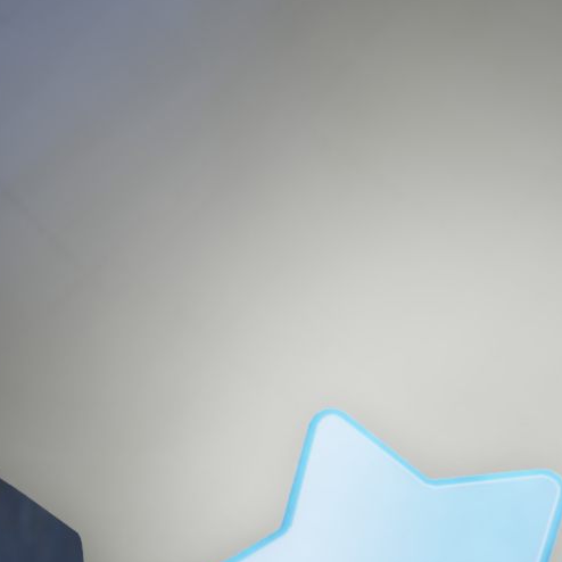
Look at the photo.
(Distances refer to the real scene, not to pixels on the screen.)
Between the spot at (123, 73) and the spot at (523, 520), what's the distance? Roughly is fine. 5 inches
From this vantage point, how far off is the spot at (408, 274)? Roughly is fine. 6 inches
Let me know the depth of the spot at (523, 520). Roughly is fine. 4 inches
